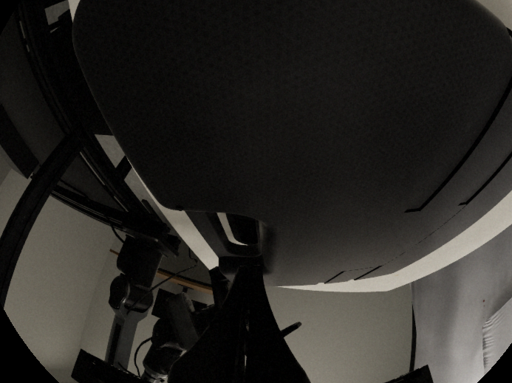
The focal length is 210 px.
The forward distance from the fingertips along the tool axis to pixel [157, 236] is 19.3 cm.
To bring the jaws onto pixel [63, 152] vertically in the wrist view, the gripper should travel 3.6 cm up.
Relative to the gripper, pixel [157, 236] is on the left.
Looking down the gripper's axis, the fingertips are behind pixel [52, 187] by 8.0 cm.
